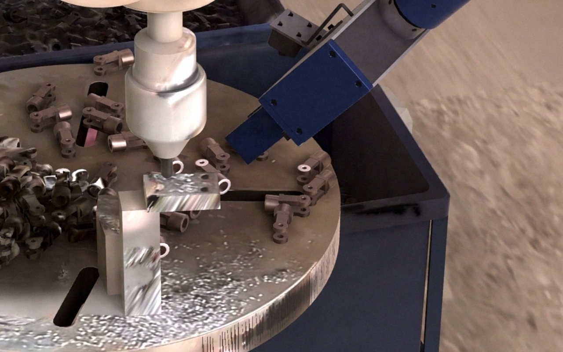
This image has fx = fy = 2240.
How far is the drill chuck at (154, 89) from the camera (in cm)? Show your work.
Actual size ~ 5.1 cm
Endpoints: (125, 89), (206, 89)
Size in the image = 206 - 125 = 81 px
Distance from the camera = focal length * actual size / size in the image = 2240 * 5.1 / 81 = 141.0 cm
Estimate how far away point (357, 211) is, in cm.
191.6
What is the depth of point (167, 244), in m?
1.573
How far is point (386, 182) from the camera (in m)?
2.065
